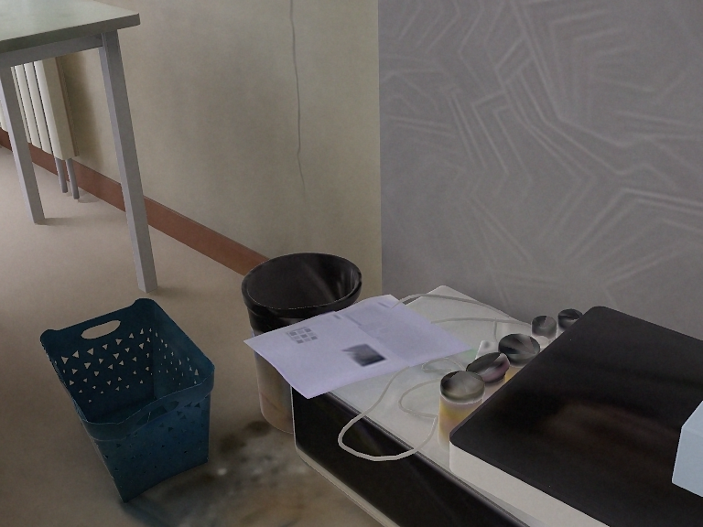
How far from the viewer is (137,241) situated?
2.22 meters

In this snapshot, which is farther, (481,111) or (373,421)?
(481,111)

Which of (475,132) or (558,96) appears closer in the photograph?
(558,96)

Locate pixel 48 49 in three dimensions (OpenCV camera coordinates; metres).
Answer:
(-0.689, -0.487, 1.872)

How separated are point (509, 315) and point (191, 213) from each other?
1184 millimetres

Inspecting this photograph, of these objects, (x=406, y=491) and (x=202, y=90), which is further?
(x=202, y=90)

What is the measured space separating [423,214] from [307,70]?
1.460ft

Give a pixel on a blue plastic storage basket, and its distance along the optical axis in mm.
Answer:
(118, 418), 1828 mm

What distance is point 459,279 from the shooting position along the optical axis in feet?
5.57

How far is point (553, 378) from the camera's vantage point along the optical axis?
3.891 feet

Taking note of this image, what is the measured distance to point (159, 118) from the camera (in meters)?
2.40

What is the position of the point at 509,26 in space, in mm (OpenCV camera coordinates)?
(266, -401, 1386)

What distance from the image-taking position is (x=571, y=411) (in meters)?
1.12

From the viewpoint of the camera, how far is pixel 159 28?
2227mm

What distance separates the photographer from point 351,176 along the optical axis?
1.88m

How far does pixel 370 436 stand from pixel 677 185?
631 mm

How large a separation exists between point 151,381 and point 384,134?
77.7 cm

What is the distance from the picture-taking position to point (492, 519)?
1190 millimetres
